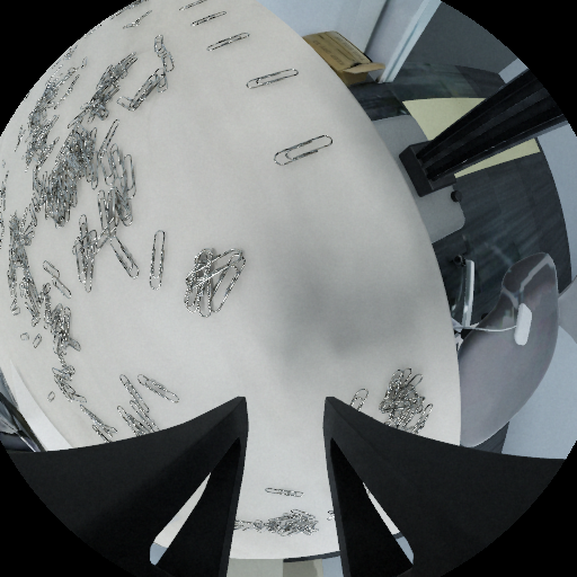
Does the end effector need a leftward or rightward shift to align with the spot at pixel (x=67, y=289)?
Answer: Left, that's it.
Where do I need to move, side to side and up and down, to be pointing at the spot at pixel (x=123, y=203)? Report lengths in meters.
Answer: 0.084 meters left and 0.083 meters up in the tool frame.
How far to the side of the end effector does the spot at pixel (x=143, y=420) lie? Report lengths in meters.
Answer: 0.092 meters left, approximately.
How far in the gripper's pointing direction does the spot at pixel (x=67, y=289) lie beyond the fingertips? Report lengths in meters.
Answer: That'd be 0.031 meters.
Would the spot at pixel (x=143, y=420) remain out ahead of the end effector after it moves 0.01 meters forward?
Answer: yes
